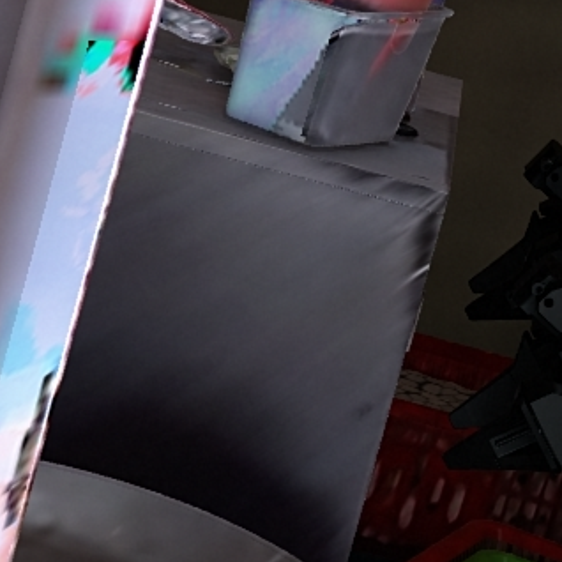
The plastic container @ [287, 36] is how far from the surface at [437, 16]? 11 centimetres
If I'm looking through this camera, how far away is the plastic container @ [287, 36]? 223 centimetres
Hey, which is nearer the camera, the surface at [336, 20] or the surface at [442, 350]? the surface at [336, 20]
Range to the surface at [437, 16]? 228 centimetres
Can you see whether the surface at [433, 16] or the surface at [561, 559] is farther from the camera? the surface at [561, 559]
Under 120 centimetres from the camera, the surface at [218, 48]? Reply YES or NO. NO
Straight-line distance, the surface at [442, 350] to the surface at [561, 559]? 52 centimetres
